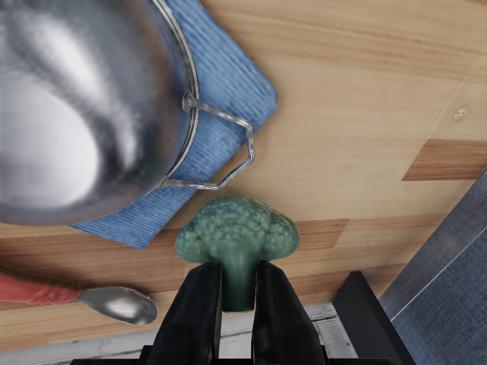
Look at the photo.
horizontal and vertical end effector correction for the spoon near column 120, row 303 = left by 0.077 meters, then down by 0.051 meters
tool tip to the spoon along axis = 0.036 meters
